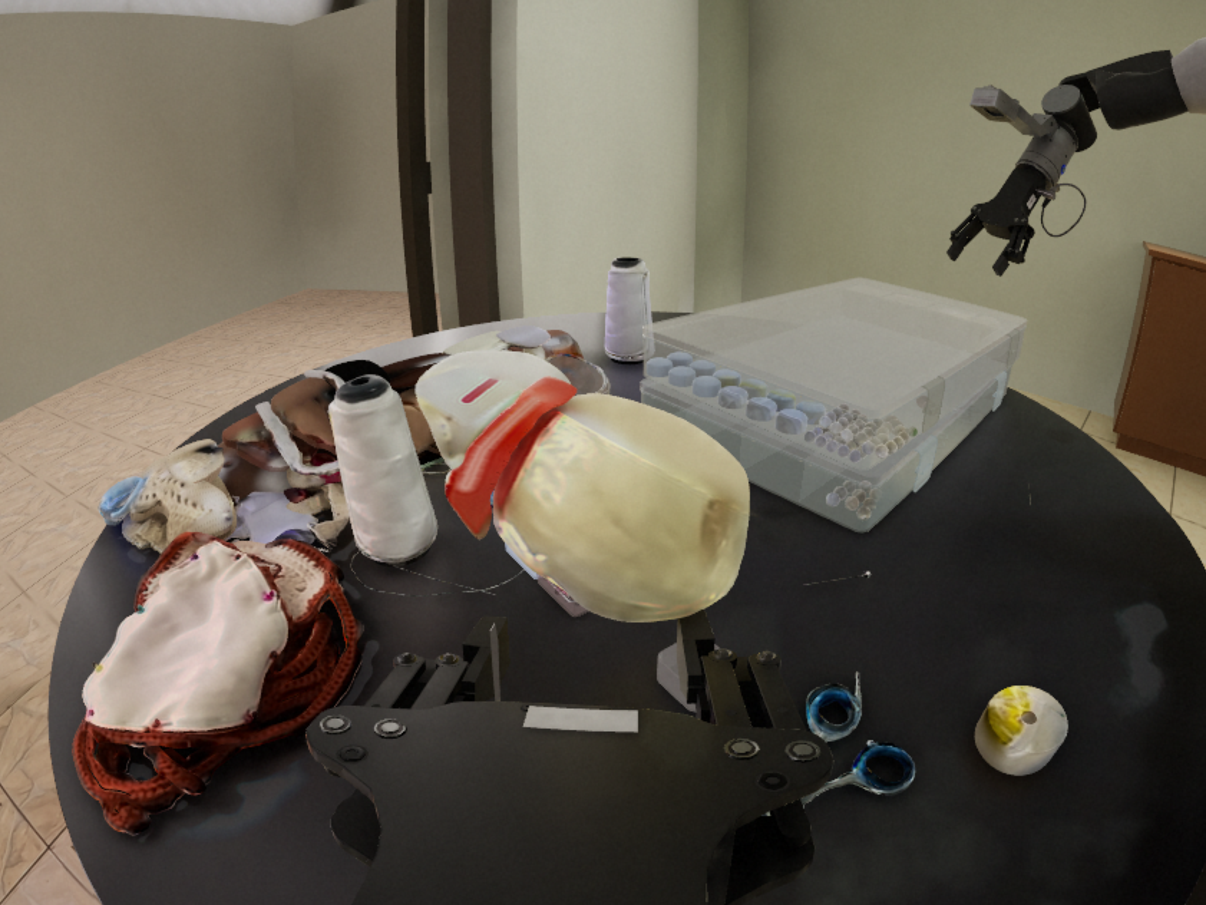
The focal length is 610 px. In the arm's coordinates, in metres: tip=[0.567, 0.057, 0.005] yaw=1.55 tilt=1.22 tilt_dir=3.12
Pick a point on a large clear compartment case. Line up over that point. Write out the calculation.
Large clear compartment case: pixel (818, 489)
Going straight down, the gripper lands at: (604, 812)
Offset right in the image ~ 0.131 m
Offset up in the image ~ 0.210 m
Image right, in the arm's axes = (cos(yaw), sin(yaw)) = (cos(1.55), sin(1.55)) = (0.021, 1.000)
Image up, in the arm's axes = (-sin(yaw), cos(yaw)) = (-1.000, 0.021)
Move = offset right * image right + offset up * image up = 0.131 * (0.021, 1.000) + 0.210 * (-1.000, 0.021) = (-0.207, 0.135) m
Target = tip + move = (0.567, 0.057) + (-0.207, 0.135) = (0.360, 0.192) m
Distance to move = sqrt((-0.207)**2 + 0.135**2) = 0.247 m
Lined up before the move (within 0.02 m)? 0.247 >= 0.02, so no
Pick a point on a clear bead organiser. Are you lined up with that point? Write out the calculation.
Clear bead organiser: pixel (881, 389)
Going straight down, the gripper lands at: (604, 812)
Offset right in the image ~ 0.167 m
Offset up in the image ~ 0.219 m
Image right, in the arm's axes = (cos(yaw), sin(yaw)) = (cos(1.55), sin(1.55)) = (0.021, 1.000)
Image up, in the arm's axes = (-sin(yaw), cos(yaw)) = (-1.000, 0.021)
Move = offset right * image right + offset up * image up = 0.167 * (0.021, 1.000) + 0.219 * (-1.000, 0.021) = (-0.215, 0.172) m
Target = tip + move = (0.567, 0.057) + (-0.215, 0.172) = (0.352, 0.229) m
Distance to move = sqrt((-0.215)**2 + 0.172**2) = 0.275 m
Lined up (within 0.02 m)? 0.275 >= 0.02, so no
